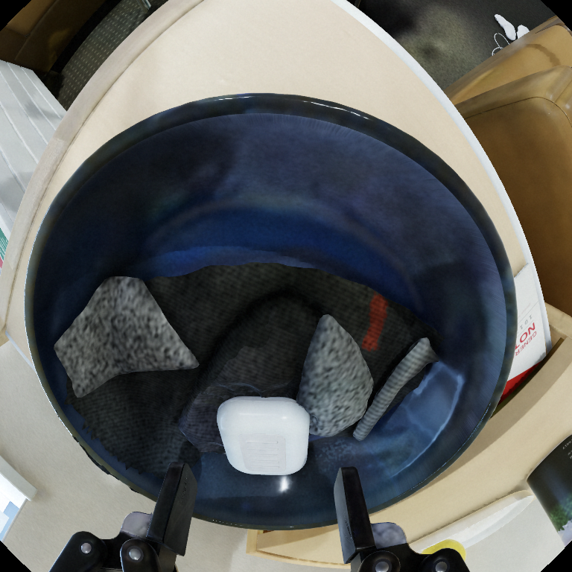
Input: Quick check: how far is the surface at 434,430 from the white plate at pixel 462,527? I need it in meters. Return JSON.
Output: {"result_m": 0.256}
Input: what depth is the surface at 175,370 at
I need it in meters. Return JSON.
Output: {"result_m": 0.109}
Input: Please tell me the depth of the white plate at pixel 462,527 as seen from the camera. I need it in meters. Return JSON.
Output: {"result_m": 0.161}
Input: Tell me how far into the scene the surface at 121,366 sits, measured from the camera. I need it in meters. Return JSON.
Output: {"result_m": 0.103}
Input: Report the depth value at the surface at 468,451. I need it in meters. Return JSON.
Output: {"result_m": 0.137}
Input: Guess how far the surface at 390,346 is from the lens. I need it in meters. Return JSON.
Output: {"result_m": 0.105}
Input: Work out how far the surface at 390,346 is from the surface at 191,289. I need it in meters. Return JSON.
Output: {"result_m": 0.086}
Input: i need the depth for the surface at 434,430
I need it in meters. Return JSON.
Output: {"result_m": 0.099}
